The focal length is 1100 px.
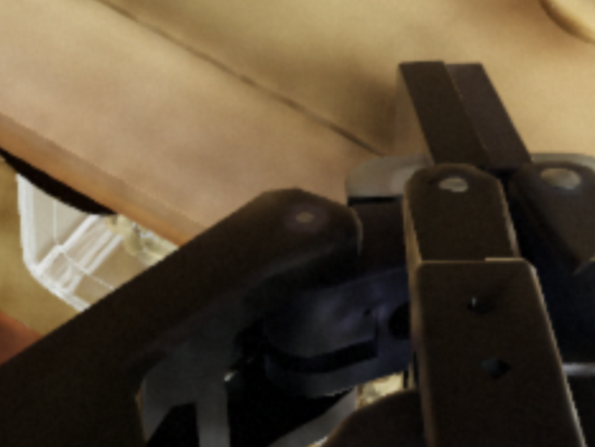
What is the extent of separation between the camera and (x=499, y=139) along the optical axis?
145 mm

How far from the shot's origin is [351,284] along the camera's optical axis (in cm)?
12.2

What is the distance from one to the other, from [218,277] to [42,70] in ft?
0.25

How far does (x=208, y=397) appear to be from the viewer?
0.366ft

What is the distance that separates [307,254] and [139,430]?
0.03 meters

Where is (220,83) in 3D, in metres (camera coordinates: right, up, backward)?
(-0.013, 0.023, -0.179)

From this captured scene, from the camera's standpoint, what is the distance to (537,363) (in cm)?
9.4

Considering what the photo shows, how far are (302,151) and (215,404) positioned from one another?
0.07 metres

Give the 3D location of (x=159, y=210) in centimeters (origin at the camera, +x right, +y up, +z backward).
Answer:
(-2.2, 0.2, -17.6)

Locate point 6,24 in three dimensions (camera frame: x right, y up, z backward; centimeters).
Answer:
(-4.7, 3.2, -17.7)

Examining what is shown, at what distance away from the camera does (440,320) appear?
0.325 feet

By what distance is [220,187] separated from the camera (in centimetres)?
17.4

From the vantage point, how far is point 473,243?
0.12 metres

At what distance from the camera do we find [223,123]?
0.580 ft

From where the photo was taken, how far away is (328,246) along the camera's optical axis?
0.389ft
